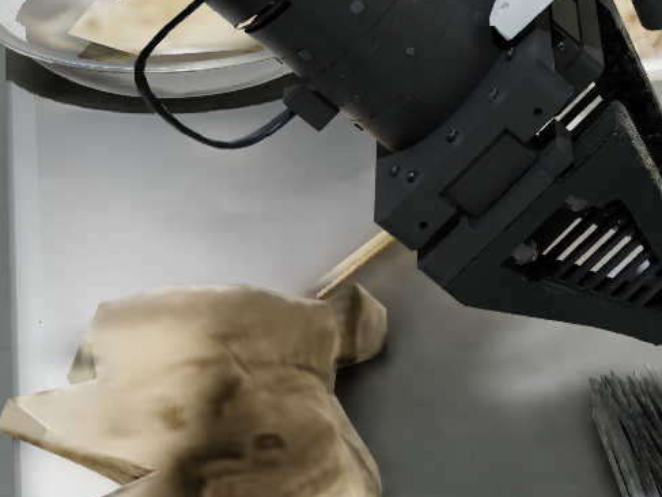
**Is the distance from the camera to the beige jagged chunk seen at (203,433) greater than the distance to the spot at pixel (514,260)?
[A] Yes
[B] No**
A

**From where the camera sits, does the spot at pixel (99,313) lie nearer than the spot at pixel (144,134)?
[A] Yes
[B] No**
A

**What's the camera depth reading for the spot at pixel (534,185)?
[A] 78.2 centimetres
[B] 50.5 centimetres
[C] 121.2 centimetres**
A

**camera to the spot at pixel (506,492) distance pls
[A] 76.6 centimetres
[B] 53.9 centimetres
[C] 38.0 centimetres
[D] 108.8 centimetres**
D

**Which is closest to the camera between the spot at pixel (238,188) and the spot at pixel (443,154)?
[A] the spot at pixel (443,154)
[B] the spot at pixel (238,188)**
A

